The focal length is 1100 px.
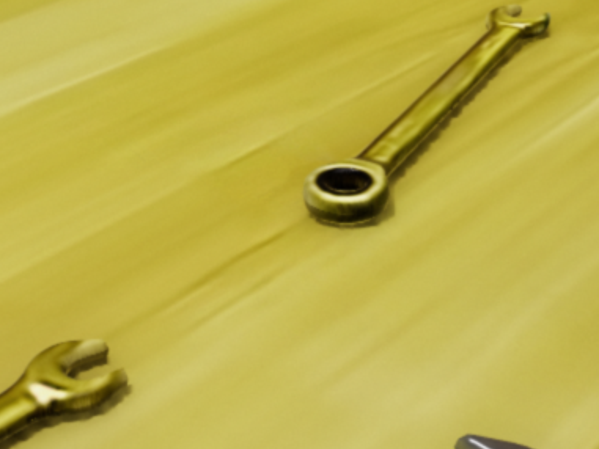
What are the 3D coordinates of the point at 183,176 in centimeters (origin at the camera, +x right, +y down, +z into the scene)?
(-3.4, -1.4, 32.2)

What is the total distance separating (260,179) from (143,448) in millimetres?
114

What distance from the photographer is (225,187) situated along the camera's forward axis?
0.32 metres

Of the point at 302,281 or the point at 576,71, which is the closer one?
the point at 302,281

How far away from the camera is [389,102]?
1.183ft

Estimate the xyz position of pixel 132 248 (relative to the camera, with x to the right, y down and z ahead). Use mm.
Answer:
(-44, 6, 290)

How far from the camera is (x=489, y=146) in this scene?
33.3cm

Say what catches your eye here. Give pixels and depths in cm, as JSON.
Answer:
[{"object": "gold ratcheting wrench", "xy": [362, 192], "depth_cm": 29.5}]

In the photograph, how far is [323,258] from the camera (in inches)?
11.17

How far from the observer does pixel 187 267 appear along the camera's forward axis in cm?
28.1

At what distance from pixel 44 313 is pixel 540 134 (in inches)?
6.36

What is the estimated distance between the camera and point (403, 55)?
15.47 inches

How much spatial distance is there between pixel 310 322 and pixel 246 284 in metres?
0.02

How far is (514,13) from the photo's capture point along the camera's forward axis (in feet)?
1.36

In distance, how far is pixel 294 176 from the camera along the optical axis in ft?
1.05

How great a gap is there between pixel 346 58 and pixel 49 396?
201mm

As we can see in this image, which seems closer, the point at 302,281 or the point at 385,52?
the point at 302,281
